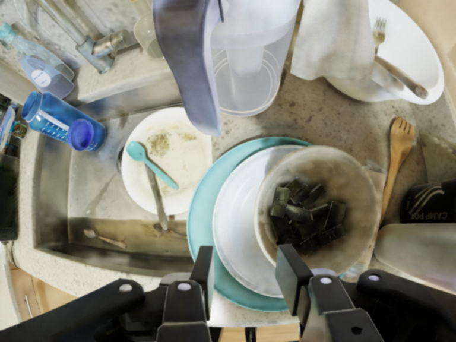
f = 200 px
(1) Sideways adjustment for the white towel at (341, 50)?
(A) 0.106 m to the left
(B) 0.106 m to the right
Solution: B
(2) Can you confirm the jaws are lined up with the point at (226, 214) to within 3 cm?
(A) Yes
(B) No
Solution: A
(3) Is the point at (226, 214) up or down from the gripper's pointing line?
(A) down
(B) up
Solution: A
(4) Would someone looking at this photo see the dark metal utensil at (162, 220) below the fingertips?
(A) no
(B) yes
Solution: A
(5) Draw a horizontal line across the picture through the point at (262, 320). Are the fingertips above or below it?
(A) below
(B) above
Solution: B
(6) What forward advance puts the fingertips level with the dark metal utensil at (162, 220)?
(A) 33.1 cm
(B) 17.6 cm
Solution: A
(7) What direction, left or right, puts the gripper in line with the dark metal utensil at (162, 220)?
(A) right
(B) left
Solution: B
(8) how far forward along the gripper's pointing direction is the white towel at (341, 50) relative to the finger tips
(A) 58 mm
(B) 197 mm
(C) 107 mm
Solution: A
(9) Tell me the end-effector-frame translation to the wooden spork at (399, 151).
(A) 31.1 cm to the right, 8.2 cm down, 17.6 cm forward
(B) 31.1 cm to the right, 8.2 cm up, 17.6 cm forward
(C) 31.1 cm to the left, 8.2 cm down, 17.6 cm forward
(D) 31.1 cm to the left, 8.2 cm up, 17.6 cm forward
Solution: B
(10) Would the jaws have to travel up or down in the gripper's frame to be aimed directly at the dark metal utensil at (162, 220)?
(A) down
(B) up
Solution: A
